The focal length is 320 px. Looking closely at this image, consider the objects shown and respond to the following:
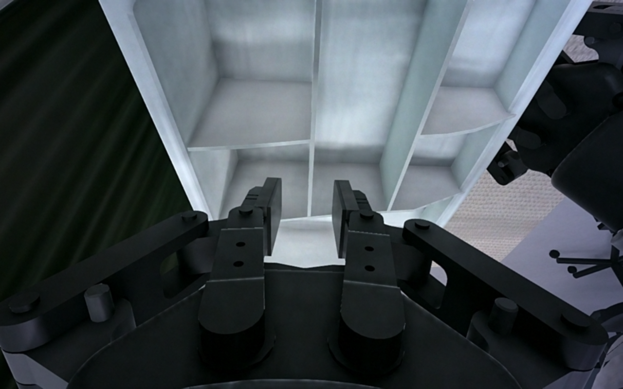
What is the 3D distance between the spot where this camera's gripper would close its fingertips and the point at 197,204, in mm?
53

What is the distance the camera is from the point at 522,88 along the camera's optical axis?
13.9 centimetres

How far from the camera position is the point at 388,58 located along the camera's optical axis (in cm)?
14.9

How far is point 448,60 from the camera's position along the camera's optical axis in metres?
0.111

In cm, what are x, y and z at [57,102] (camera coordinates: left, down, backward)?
(42.3, -15.2, -53.6)

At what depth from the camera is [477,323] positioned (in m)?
0.080

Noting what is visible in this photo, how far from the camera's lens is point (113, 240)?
56.0 centimetres

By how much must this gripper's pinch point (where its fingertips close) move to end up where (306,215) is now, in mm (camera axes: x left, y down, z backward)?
(0, 8, -26)

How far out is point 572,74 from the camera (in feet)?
0.638

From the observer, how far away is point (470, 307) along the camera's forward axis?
0.290 feet

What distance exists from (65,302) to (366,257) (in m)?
0.069

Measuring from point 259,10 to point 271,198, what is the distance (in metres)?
0.078

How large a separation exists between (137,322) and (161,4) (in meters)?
0.096

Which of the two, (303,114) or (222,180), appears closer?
(303,114)

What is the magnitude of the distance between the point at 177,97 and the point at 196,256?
0.189 ft

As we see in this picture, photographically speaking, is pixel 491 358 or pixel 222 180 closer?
pixel 491 358

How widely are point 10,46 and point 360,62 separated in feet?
2.023

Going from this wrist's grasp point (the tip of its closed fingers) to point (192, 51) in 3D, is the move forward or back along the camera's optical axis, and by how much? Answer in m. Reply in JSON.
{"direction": "back", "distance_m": 0.030}

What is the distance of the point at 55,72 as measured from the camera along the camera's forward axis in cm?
54.8

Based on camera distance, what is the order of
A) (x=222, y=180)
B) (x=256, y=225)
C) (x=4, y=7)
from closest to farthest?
(x=256, y=225), (x=222, y=180), (x=4, y=7)

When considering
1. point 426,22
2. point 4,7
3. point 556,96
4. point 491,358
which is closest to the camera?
point 491,358

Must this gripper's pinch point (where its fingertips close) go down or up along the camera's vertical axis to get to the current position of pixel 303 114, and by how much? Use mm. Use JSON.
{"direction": "up", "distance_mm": 40}

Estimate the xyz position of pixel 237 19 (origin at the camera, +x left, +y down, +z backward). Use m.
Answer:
(0.031, -0.074, -0.137)

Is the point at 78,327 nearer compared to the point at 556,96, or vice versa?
the point at 78,327

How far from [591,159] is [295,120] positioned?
169 millimetres

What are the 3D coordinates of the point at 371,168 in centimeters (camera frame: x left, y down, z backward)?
(-3.8, -1.6, -20.4)

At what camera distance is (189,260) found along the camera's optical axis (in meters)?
0.109
